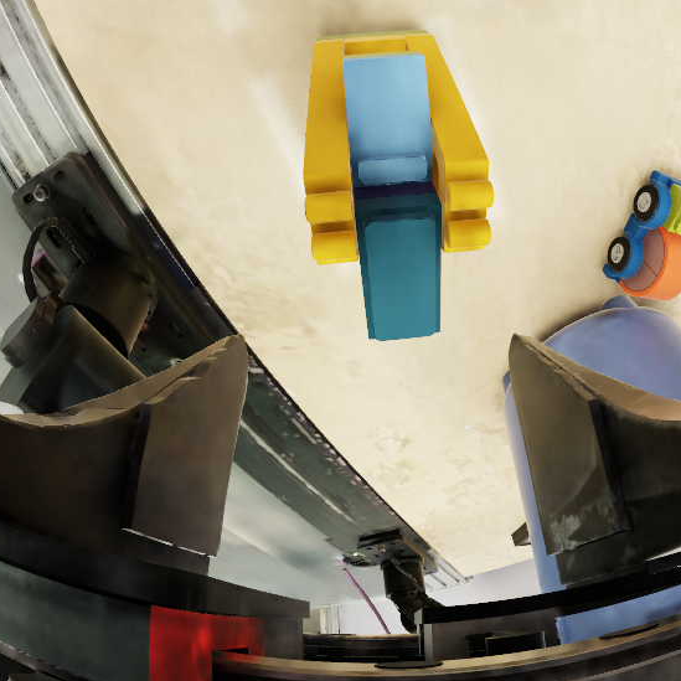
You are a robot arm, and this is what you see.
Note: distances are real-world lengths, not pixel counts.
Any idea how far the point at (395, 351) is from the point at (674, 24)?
~0.340 m
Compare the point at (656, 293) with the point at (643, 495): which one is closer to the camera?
The point at (643, 495)
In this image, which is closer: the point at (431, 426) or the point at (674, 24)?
The point at (674, 24)
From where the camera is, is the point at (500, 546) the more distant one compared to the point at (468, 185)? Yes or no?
Yes
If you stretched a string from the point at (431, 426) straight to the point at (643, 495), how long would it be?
~0.417 m
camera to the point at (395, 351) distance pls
~0.400 m
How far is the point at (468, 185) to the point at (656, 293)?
~0.244 m
